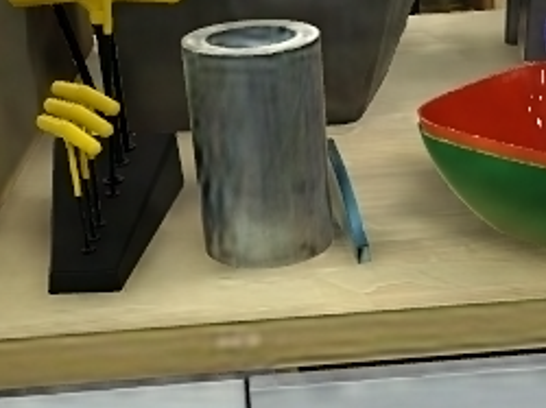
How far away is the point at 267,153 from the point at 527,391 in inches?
9.42

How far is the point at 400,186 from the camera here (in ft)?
3.130

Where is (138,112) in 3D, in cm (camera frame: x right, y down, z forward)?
(-12.6, -8.6, 111.6)

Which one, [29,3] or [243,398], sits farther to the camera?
[29,3]

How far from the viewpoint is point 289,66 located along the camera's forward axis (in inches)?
30.71

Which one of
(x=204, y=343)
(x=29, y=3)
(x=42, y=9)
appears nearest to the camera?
(x=204, y=343)

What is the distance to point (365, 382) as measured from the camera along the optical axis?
0.770 metres

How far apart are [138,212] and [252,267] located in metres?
0.099

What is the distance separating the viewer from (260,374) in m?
0.792

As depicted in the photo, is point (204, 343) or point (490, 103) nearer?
point (204, 343)

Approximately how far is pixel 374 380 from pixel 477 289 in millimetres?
92

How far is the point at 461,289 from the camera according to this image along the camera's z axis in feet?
2.538

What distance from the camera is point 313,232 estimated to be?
83.2 cm

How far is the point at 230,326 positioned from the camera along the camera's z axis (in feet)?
2.497

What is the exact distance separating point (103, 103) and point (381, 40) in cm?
37.6

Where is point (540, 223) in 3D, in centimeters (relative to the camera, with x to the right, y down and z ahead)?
(18.3, 1.3, 78.3)

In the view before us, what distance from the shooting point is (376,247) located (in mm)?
847
